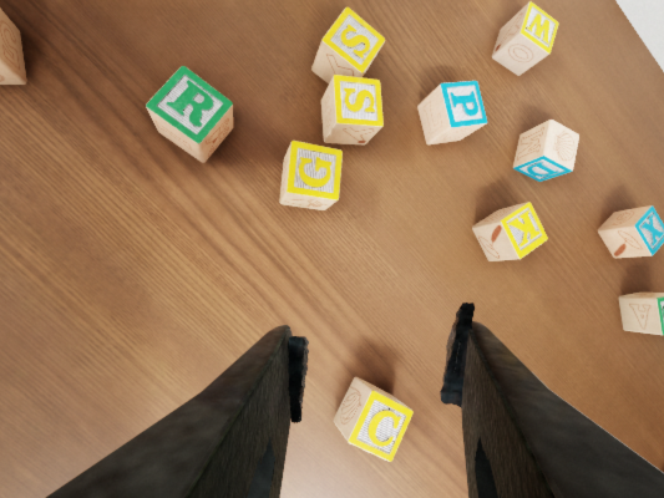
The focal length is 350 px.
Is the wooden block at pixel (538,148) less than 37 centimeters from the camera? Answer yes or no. yes
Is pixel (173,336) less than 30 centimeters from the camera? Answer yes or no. yes
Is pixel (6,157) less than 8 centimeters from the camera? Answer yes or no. no
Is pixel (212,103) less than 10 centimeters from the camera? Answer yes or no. no
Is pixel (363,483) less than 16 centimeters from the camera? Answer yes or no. no
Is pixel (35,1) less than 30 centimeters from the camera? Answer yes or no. yes
